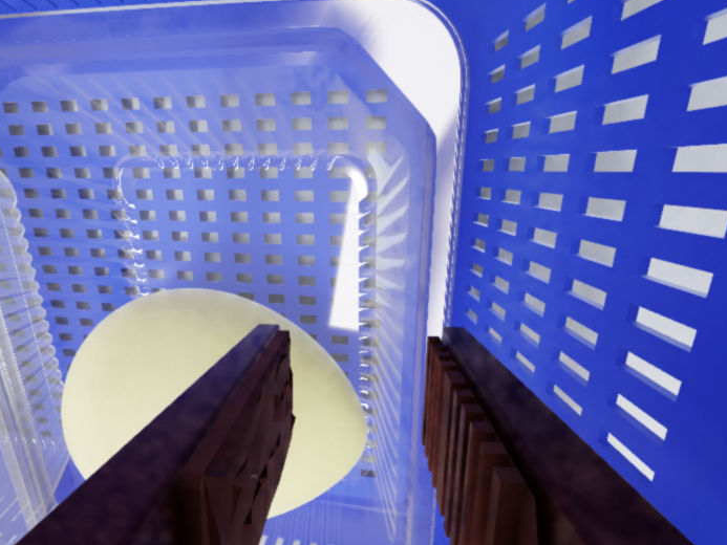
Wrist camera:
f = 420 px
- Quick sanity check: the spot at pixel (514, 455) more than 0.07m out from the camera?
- No
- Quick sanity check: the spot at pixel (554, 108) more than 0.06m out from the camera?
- Yes
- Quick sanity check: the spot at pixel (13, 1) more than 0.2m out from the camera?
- No
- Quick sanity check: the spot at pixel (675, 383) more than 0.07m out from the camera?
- Yes
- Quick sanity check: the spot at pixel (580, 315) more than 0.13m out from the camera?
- No
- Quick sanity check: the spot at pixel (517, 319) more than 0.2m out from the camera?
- No
